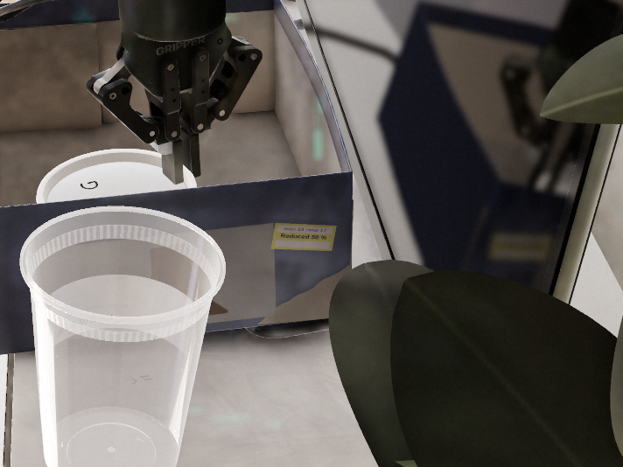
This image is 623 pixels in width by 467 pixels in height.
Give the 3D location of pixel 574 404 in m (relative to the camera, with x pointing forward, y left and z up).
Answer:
(0.476, -0.080, -0.052)

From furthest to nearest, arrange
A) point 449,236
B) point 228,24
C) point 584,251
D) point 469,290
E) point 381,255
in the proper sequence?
point 228,24 → point 381,255 → point 449,236 → point 584,251 → point 469,290

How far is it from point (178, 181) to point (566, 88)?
701mm

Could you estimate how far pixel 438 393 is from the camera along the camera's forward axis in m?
0.473

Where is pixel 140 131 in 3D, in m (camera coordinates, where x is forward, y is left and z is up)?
(1.110, 0.121, 0.072)

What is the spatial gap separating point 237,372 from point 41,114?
0.345 meters

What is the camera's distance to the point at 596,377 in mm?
468

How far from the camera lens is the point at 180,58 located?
3.616 feet

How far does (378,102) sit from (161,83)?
0.168m

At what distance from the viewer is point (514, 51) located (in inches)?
34.20

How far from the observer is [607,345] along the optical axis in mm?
460

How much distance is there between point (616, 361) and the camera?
424 millimetres

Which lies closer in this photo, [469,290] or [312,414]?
[469,290]

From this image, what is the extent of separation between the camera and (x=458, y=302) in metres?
0.467

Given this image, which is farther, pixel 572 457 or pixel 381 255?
pixel 381 255

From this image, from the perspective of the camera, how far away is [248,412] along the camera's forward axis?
1023mm

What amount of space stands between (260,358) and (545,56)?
34.7 cm
